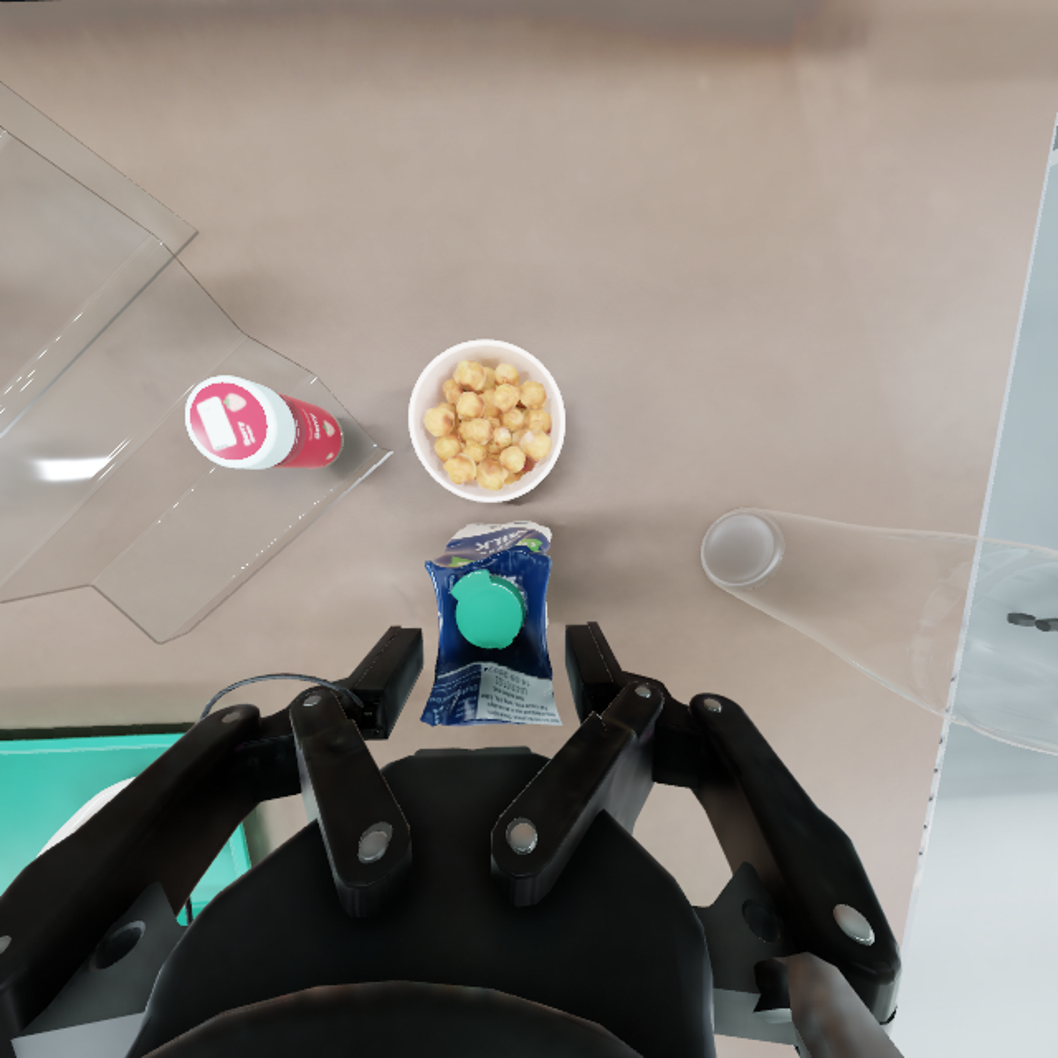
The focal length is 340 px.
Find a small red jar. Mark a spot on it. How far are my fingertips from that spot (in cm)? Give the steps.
Where the fingertips would meet: at (495, 635), depth ≈ 17.3 cm
Small red jar: at (319, 438), depth ≈ 25.1 cm
Ahead = object depth − fingertip depth = 25.1 − 17.3 = 7.8 cm
Right of the fingertips ≈ -14.0 cm
Down from the fingertips ≈ -12.1 cm
Total distance = √(ahead² + right² + down²) = √(7.8² + (-14.0)² + (-12.1)²) = 20.1 cm
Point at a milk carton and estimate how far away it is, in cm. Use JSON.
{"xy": [481, 676], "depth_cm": 15.5}
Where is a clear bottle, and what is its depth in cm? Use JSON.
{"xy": [915, 630], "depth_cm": 15.2}
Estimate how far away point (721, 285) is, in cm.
30.2
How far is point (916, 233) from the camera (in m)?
0.298
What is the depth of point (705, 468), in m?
0.328
